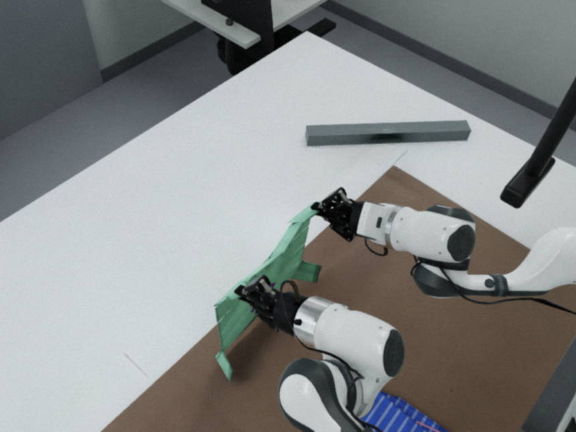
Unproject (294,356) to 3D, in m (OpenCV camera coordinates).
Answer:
(0.019, 0.391, 1.518)

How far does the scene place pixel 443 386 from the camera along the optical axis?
1492 mm

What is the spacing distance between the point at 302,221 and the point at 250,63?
181.9cm

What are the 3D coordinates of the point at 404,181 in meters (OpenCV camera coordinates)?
(0.416, -0.124, 1.967)

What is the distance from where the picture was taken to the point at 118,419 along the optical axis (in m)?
1.380

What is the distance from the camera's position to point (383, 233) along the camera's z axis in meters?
1.055

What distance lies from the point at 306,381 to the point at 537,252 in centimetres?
56.6

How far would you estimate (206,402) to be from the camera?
142.2 cm

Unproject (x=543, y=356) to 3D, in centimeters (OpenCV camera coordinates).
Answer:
(71.8, 39.6, 156.6)

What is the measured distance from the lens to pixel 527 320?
163.6cm

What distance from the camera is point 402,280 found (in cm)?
169.9

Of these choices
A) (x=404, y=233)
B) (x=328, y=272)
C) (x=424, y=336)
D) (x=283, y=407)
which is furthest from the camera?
(x=328, y=272)

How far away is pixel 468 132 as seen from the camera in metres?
2.089

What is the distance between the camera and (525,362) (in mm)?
1551

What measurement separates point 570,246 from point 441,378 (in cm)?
61.1

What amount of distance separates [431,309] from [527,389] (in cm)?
32.4

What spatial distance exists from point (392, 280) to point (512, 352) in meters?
0.385

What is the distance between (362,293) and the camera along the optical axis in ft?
5.451

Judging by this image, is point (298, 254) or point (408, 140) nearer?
point (298, 254)

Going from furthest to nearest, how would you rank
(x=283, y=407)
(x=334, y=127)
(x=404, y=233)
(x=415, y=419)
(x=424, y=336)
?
1. (x=334, y=127)
2. (x=424, y=336)
3. (x=415, y=419)
4. (x=404, y=233)
5. (x=283, y=407)

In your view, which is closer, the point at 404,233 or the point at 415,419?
the point at 404,233

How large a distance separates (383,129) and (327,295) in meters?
0.736

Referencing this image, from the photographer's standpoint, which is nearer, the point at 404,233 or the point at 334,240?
the point at 404,233
